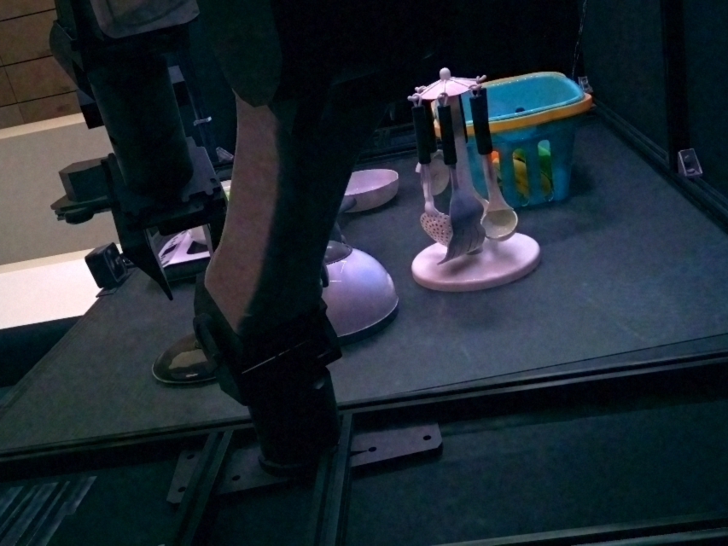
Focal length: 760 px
Input: Measure the surface at (122, 360) to the slotted turner at pixel (467, 237), straight line. [m] Use a full sentence.
Output: From the surface at (122, 360) to the slotted turner at pixel (467, 237) it is 0.379 metres.
Input: Along the viewing direction, how far away is the serving spoon at pixel (496, 226), in m? Use a full sentence.
Output: The camera is separated from the serving spoon at pixel (496, 226) by 0.808 metres.
Input: Let me know the depth of the surface at (532, 373). [m] Use a full sentence.
Output: The surface at (532, 373) appears at a camera distance of 0.607 metres.
Input: Estimate the camera's range to the skimmer at pixel (422, 130). [m] Use a full sentence.
Output: The image puts the skimmer at pixel (422, 130) at a depth of 0.763 metres.
Input: What's the camera-distance offset of the teal basket at pixel (552, 131) beyond the slotted turner at pixel (467, 237), in m? Use a full sentence.
Output: Relative to the camera, the teal basket at pixel (552, 131) is deeper than the slotted turner at pixel (467, 237) by 0.121 metres.
Input: Find the depth of the surface at (649, 158). [m] Use a full sentence.
Output: The surface at (649, 158) is at a depth of 1.037 metres.
Input: Can you measure the surface at (224, 330) to the skimmer at pixel (422, 130), in m? Use a full sentence.
Output: Between the surface at (224, 330) and the skimmer at pixel (422, 130), the distance is 0.349 metres.
Input: camera to the surface at (212, 78) distance pls
[m] Use a full sentence.
Output: The range from the camera to the surface at (212, 78) is 1.526 metres.
